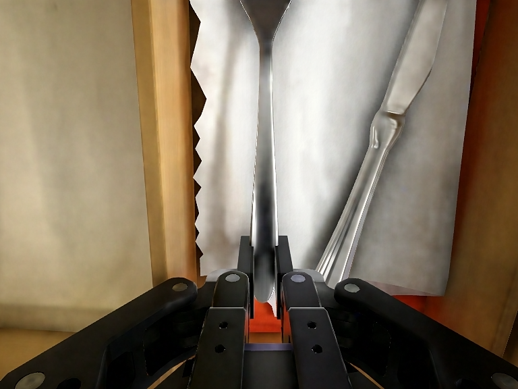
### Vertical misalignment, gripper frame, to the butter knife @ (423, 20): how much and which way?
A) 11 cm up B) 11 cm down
A

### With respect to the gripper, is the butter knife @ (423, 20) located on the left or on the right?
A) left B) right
B

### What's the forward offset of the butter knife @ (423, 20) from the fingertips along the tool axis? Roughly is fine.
1 cm

